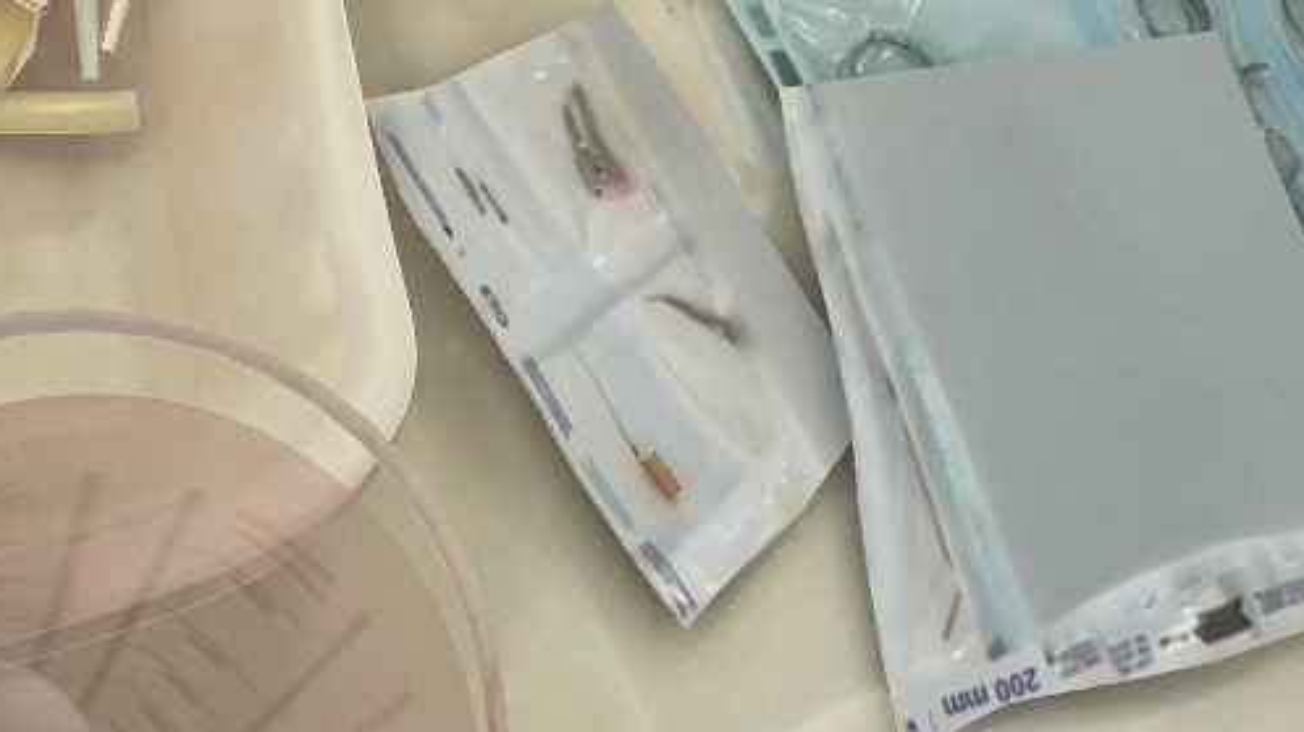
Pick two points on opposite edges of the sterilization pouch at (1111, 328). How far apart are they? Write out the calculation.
True span ~ 16.2 cm
Edge pixels: (1059, 49), (1175, 668)
Apparent span = sqrt((1175 - 1059)**2 + (668 - 49)**2) = 630 px
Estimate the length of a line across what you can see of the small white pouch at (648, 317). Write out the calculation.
True span ~ 12.3 cm
Edge pixels: (485, 60), (784, 529)
Apparent span = sqrt((784 - 485)**2 + (529 - 60)**2) = 556 px
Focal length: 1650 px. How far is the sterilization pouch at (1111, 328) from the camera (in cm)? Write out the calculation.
Depth = focal length * true span / apparent span = 1650 * 16.2 / 630 = 42.4 cm
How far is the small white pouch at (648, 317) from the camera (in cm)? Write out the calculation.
Depth = focal length * true span / apparent span = 1650 * 12.3 / 556 = 36.5 cm
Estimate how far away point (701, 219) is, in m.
0.392
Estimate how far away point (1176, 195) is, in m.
0.451
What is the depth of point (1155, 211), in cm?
44.5
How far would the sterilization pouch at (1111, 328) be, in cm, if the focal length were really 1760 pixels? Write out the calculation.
Depth = focal length * true span / apparent span = 1760 * 16.2 / 630 = 45.3 cm
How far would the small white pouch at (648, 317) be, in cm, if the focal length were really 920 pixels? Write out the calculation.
Depth = focal length * true span / apparent span = 920 * 12.3 / 556 = 20.4 cm
